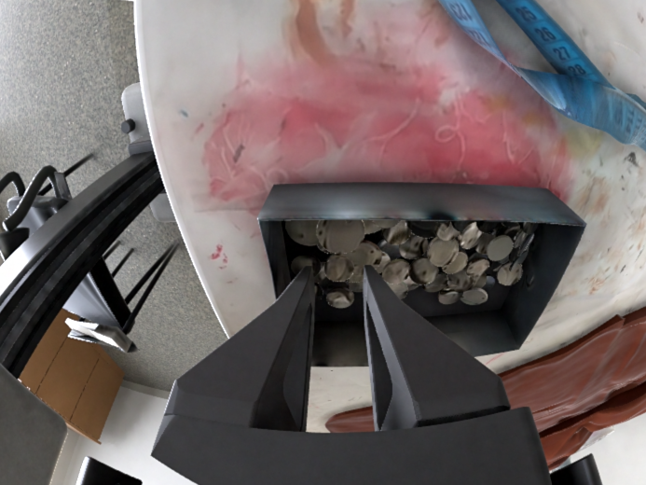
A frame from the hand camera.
**Pick the nearer of pixel (263, 18) and the shiny round disc at pixel (342, 269). Answer in JSON.**
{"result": "pixel (263, 18)"}

**Compare the depth of the chair at pixel (89, 297) and the blue tape measure at pixel (579, 93); which is closer to the camera? Answer in JSON.**
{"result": "blue tape measure"}

**Calculate the distance from pixel (155, 209) to pixel (134, 248). In metres, please. A rough figure will do. Answer in JSON.**
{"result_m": 0.52}

